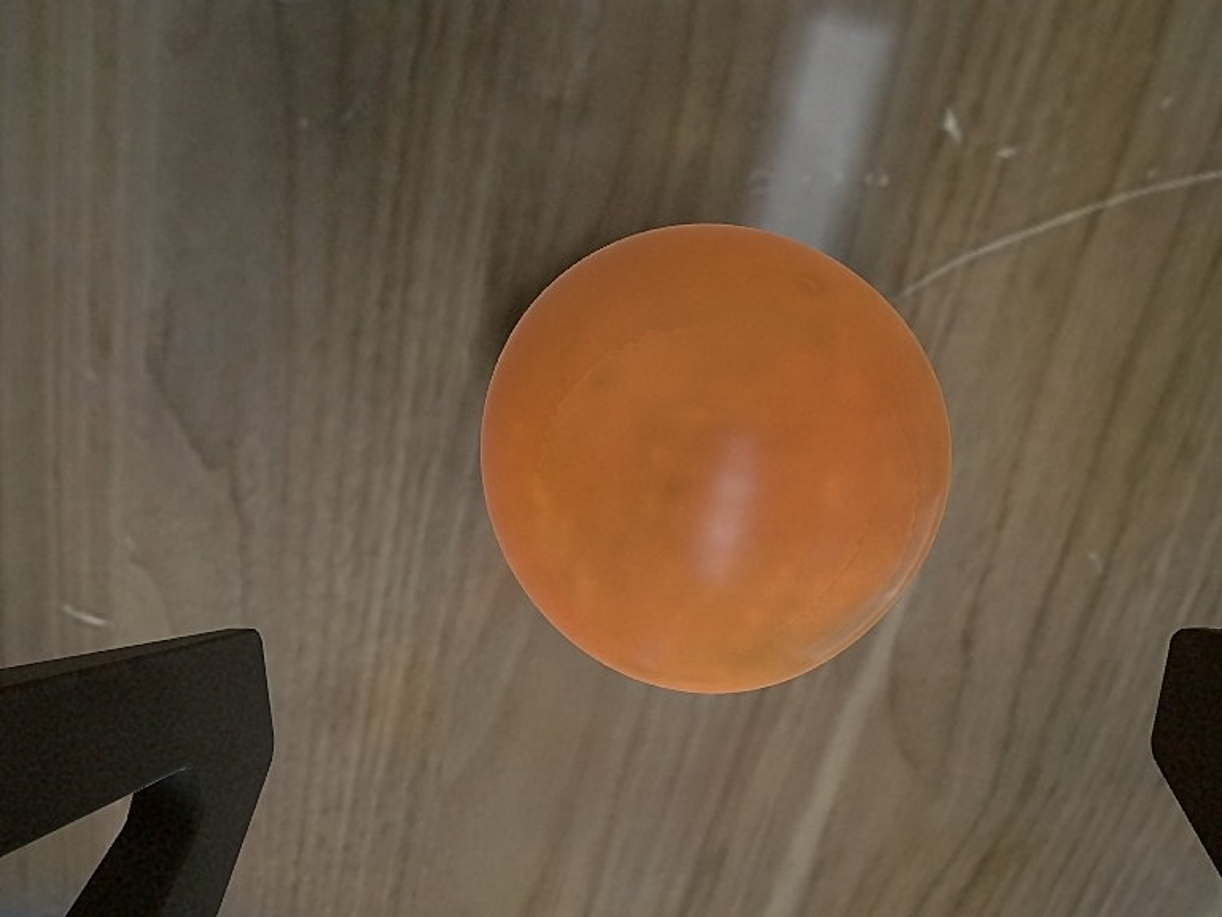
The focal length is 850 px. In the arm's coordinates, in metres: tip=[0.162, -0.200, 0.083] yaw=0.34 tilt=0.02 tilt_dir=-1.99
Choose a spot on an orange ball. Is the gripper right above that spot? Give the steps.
Orange ball: pixel (742, 452)
Where the gripper would land: (692, 568)
Gap right in the image ≈ 0.006 m
Gap up in the image ≈ 0.016 m
Image right, in the arm's axes = (cos(yaw), sin(yaw)) = (cos(0.34), sin(0.34)) = (0.943, 0.333)
Image up, in the arm's axes = (-sin(yaw), cos(yaw)) = (-0.333, 0.943)
Move = gap right × image right + gap up × image up = 0.006 × (0.943, 0.333) + 0.016 × (-0.333, 0.943) = (0.000, 0.017) m
Target = tip + move = (0.162, -0.200) + (0.000, 0.017) = (0.162, -0.183) m
Distance to move = √(0.000² + 0.017²) = 0.017 m
Lined up (within 0.02 m)? 0.017 < 0.02, so yes
